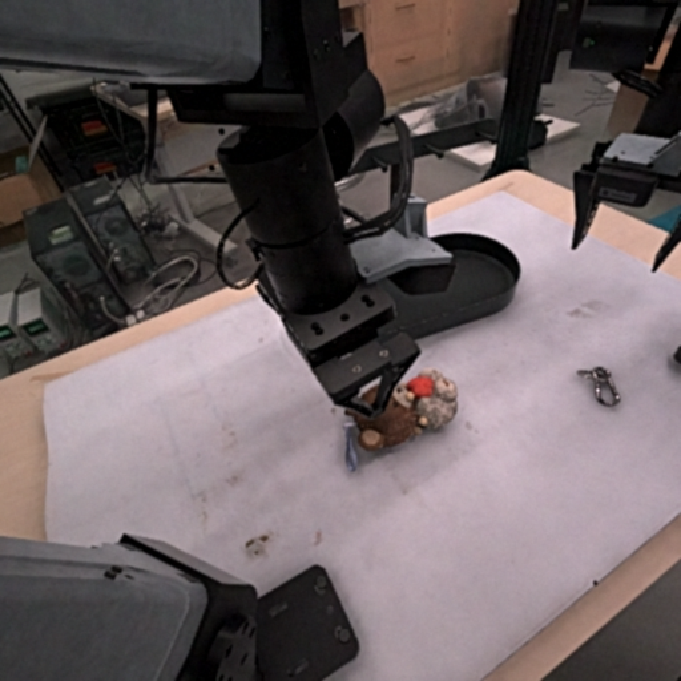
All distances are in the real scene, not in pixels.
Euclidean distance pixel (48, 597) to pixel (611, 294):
62 cm
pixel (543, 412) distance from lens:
44 cm
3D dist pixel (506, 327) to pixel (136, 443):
46 cm
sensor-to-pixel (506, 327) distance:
52 cm
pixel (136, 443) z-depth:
47 cm
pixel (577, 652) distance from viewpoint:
79 cm
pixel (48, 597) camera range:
13 cm
